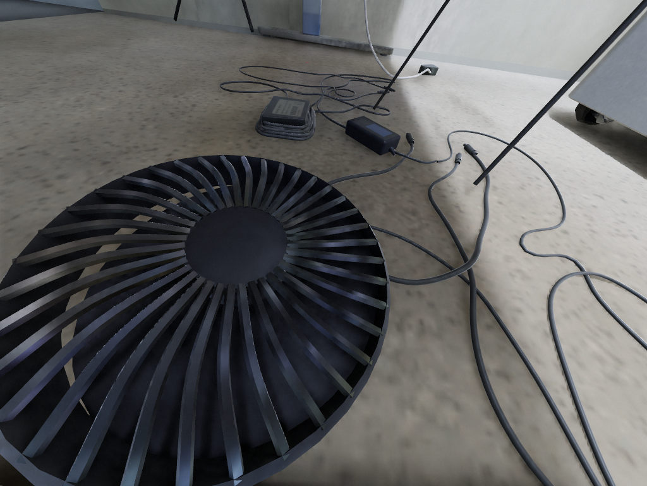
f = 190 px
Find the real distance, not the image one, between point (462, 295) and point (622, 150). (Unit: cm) 73.7
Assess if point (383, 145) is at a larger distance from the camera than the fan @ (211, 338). yes
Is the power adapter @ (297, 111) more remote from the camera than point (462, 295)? yes
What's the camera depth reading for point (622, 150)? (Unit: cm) 48.5
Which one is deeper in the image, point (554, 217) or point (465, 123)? point (465, 123)
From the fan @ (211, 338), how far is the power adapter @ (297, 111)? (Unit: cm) 41.7
